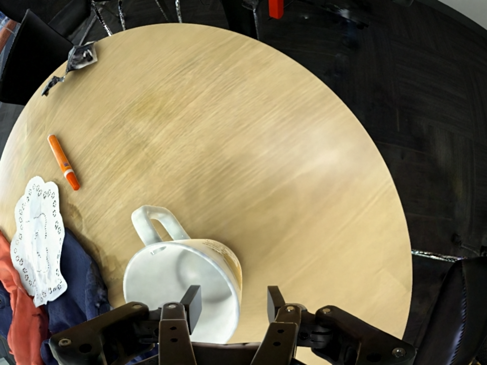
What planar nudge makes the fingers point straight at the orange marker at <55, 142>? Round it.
left by 30 centimetres / up by 16 centimetres
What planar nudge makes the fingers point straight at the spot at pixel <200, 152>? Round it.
left by 4 centimetres / up by 12 centimetres
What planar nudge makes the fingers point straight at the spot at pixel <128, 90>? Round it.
left by 16 centimetres / up by 22 centimetres
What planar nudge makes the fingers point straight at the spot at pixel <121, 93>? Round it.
left by 17 centimetres / up by 22 centimetres
